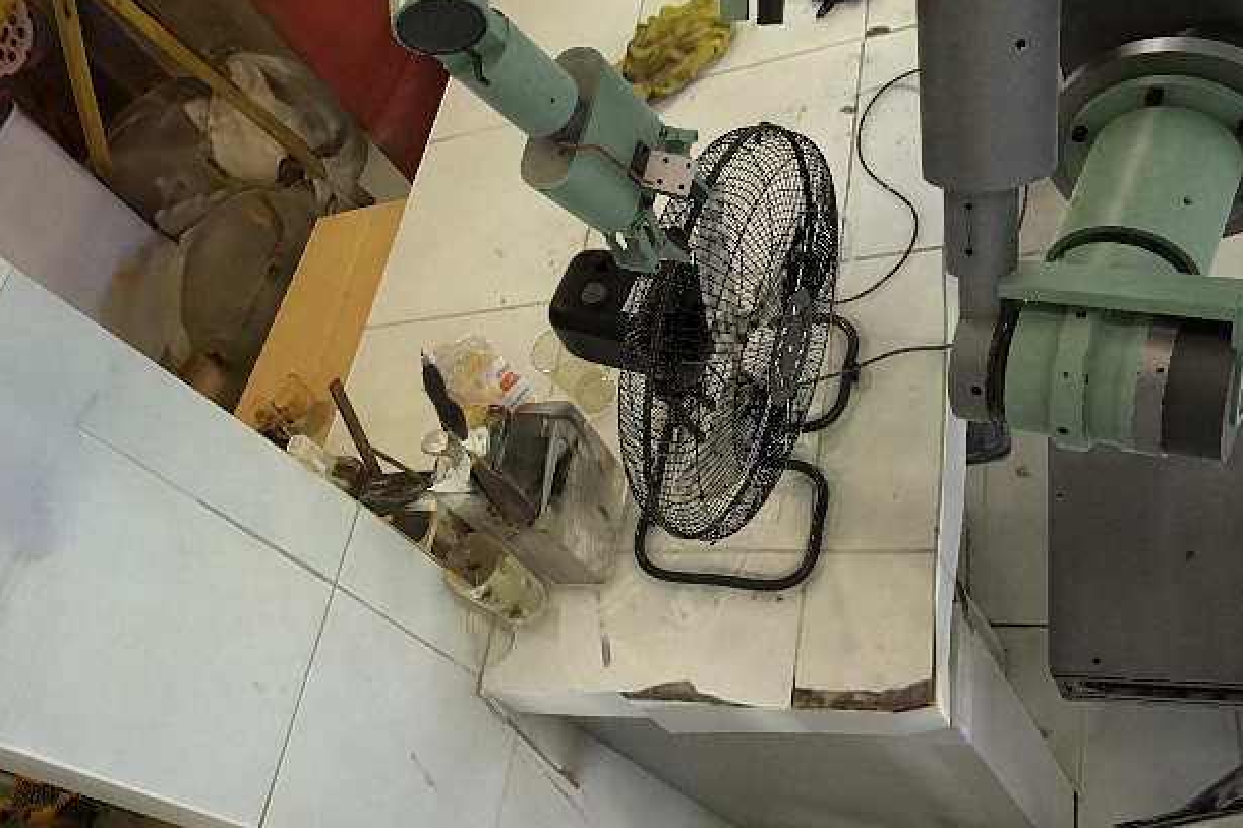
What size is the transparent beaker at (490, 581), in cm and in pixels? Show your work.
Actual size ≈ 13.9 cm
Edge pixels: (453, 544), (530, 621)
Size in pixels = √((530 − 453)² + (621 − 544)²) = 109 px
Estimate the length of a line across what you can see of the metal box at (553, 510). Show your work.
Actual size ≈ 21.5 cm
Edge pixels: (542, 573), (573, 403)
Size in pixels = √((573 − 542)² + (573 − 403)²) = 173 px
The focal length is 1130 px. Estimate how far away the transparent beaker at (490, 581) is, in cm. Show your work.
Distance from the camera = focal length × actual size / size in pixels = 1130 × 13.9 / 109 = 144.1 cm
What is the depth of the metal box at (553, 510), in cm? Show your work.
Distance from the camera = focal length × actual size / size in pixels = 1130 × 21.5 / 173 = 140.4 cm
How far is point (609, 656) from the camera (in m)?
1.323
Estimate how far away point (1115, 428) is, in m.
0.653
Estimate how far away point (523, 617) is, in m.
1.388
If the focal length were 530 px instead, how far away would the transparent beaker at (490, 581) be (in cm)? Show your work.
Distance from the camera = focal length × actual size / size in pixels = 530 × 13.9 / 109 = 67.6 cm
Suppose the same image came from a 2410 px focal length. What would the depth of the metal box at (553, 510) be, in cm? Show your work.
Distance from the camera = focal length × actual size / size in pixels = 2410 × 21.5 / 173 = 299.5 cm
